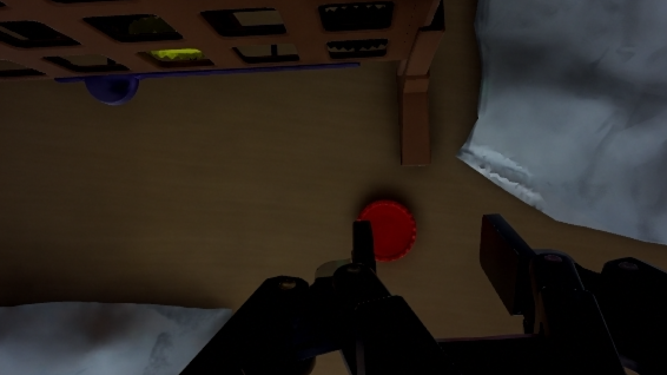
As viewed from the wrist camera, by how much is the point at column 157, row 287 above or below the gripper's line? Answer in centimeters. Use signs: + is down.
5.3
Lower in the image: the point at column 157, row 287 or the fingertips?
the point at column 157, row 287
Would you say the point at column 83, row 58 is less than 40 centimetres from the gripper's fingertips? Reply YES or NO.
YES
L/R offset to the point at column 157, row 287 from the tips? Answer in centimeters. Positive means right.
-13.4
